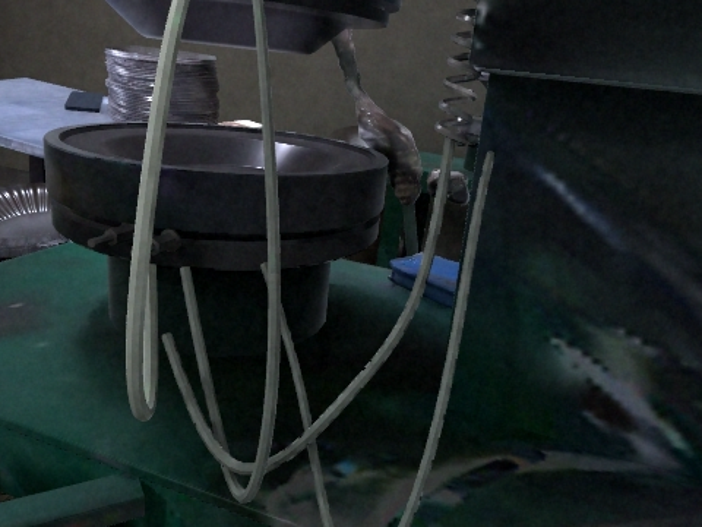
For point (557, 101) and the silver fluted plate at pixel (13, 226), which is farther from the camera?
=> The silver fluted plate at pixel (13, 226)
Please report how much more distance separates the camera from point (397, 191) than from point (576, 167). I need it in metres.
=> 0.909 metres
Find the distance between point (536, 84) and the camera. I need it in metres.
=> 0.304 metres
